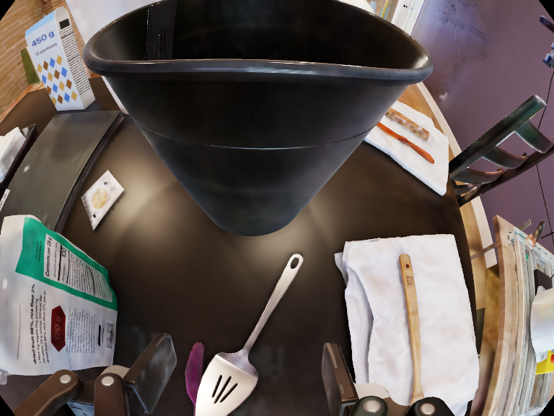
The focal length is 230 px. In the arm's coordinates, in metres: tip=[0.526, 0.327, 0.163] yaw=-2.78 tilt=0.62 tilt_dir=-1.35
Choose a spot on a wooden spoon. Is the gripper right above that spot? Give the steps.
Wooden spoon: at (408, 285)
Where the gripper would land: (250, 337)
Error right in the picture ≈ 0.220 m
Error up in the picture ≈ 0.056 m
Picture right, in the arm's axes = (cos(yaw), sin(yaw)) = (cos(-2.78), sin(-2.78)) = (-0.935, -0.354)
Picture up, in the arm's axes = (-sin(yaw), cos(yaw)) = (0.354, -0.935)
Move = error right · picture right + error up · picture up = 0.220 · (-0.935, -0.354) + 0.056 · (0.354, -0.935) = (-0.186, -0.130) m
New position = tip + move = (0.526, 0.327) + (-0.186, -0.130) = (0.340, 0.197) m
Length of the move = √((-0.186)² + (-0.130)²) = 0.227 m
Lined up (within 0.02 m)? 0.227 ≥ 0.02, so no
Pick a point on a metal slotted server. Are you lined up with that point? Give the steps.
Metal slotted server: at (241, 362)
Where the gripper would land: (250, 337)
Error right in the picture ≈ -0.011 m
Error up in the picture ≈ -0.033 m
Picture right, in the arm's axes = (cos(yaw), sin(yaw)) = (cos(-2.78), sin(-2.78)) = (-0.935, -0.354)
Picture up, in the arm's axes = (-sin(yaw), cos(yaw)) = (0.354, -0.935)
Move = error right · picture right + error up · picture up = -0.011 · (-0.935, -0.354) + (-0.033) · (0.354, -0.935) = (-0.001, 0.035) m
New position = tip + move = (0.526, 0.327) + (-0.001, 0.035) = (0.525, 0.362) m
Length of the move = √((-0.001)² + 0.035²) = 0.035 m
Lined up (within 0.02 m)? 0.035 ≥ 0.02, so no
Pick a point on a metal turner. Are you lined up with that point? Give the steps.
Metal turner: at (159, 14)
Where the gripper would land: (250, 337)
Error right in the picture ≈ -0.100 m
Error up in the picture ≈ 0.229 m
Picture right, in the arm's axes = (cos(yaw), sin(yaw)) = (cos(-2.78), sin(-2.78)) = (-0.935, -0.354)
Picture up, in the arm's axes = (-sin(yaw), cos(yaw)) = (0.354, -0.935)
Move = error right · picture right + error up · picture up = -0.100 · (-0.935, -0.354) + 0.229 · (0.354, -0.935) = (0.175, -0.179) m
New position = tip + move = (0.526, 0.327) + (0.175, -0.179) = (0.701, 0.148) m
Length of the move = √(0.175² + (-0.179)²) = 0.250 m
Lined up (within 0.02 m)? 0.250 ≥ 0.02, so no
